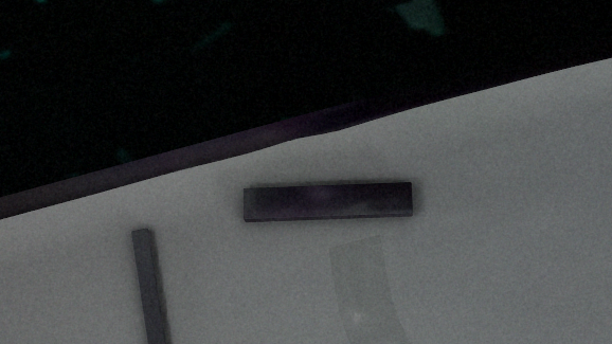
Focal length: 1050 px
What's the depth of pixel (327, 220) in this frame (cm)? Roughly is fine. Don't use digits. One hundred seventy-eight centimetres.
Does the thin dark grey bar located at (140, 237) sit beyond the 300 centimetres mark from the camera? No.
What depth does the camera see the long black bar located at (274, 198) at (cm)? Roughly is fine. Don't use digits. One hundred seventy-six centimetres.
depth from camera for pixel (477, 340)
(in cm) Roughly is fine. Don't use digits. One hundred seventy centimetres.
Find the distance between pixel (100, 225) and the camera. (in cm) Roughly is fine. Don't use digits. One hundred eighty centimetres.
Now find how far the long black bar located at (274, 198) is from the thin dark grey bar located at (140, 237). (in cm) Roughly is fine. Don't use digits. Twenty-four centimetres.
